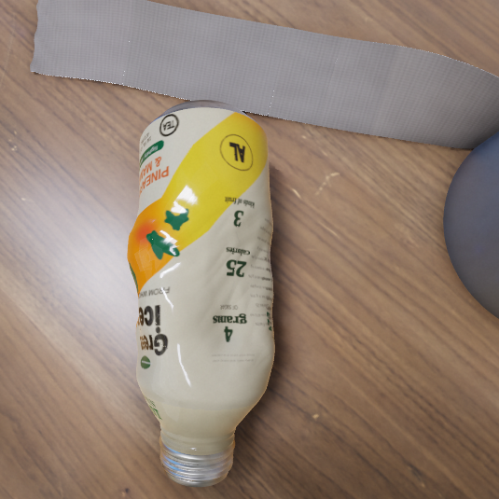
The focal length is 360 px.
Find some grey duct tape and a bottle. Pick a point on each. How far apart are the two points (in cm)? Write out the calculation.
Grey duct tape: at (485, 234), depth ~ 18.2 cm
Bottle: at (209, 256), depth ~ 15.5 cm
Offset across the image ~ 13.9 cm
Depth offset = 18.2 - 15.5 = 2.7 cm
Distance = sqrt(offset across the image**2 + depth offset**2) = sqrt(13.9**2 + 2.7**2) = 14.2 cm
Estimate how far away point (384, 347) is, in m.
0.212
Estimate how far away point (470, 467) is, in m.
0.205
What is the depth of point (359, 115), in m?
0.218
